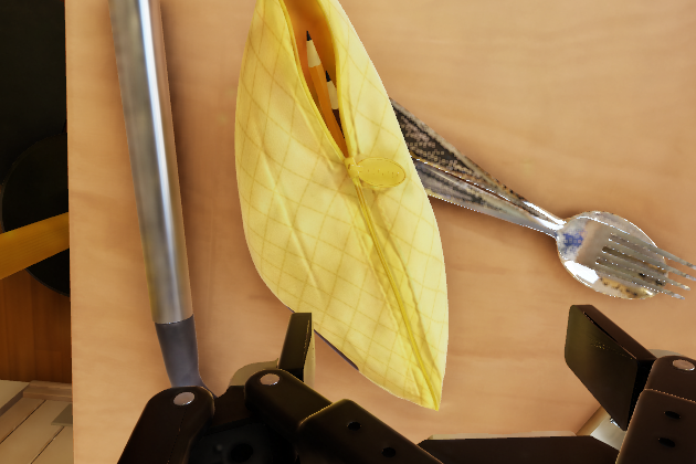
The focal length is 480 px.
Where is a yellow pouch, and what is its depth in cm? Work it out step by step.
Position in the image: (359, 211)
Edge pixels: (239, 199), (405, 144)
Apparent size = √((405 − 239)² + (199 − 144)²) = 175 px
Physical size ≈ 7.6 cm
Depth = focal length × physical size / apparent size = 480 × 7.6 / 175 = 20.8 cm
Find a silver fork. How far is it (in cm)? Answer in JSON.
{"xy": [576, 239], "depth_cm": 26.0}
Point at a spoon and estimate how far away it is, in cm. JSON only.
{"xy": [432, 151], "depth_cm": 24.9}
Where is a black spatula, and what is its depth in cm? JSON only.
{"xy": [139, 50], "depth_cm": 21.4}
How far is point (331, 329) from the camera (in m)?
0.231
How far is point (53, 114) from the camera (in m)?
0.930
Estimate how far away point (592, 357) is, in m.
0.141
